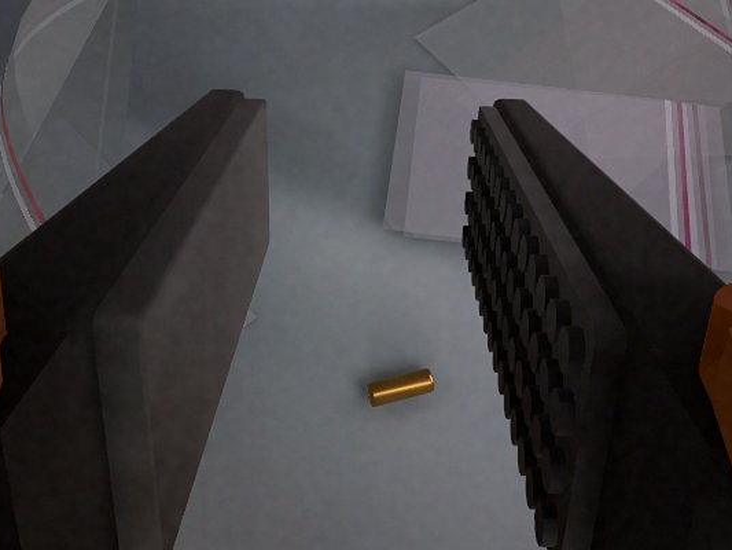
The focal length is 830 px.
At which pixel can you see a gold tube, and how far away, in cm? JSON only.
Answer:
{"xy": [409, 384], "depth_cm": 24.1}

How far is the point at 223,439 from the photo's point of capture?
0.790 ft

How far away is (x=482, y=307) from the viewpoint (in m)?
0.092

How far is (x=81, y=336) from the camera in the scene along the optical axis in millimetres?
48

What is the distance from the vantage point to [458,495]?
234mm

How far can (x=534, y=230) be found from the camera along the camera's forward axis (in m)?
0.069

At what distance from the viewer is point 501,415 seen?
245mm

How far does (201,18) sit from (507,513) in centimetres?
21.5

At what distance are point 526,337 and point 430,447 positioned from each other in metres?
0.180

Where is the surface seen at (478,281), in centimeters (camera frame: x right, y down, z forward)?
(1.3, 0.1, 9.5)

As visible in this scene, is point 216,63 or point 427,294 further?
point 216,63

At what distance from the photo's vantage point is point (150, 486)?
0.180ft

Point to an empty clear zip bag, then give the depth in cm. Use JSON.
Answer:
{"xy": [584, 54], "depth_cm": 30.8}

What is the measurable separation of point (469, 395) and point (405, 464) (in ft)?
0.094

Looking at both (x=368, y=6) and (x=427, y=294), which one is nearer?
(x=427, y=294)

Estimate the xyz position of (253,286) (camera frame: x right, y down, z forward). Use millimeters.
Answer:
(-13, 1, 99)

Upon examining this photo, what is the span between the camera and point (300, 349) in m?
0.255

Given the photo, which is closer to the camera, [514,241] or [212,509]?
[514,241]
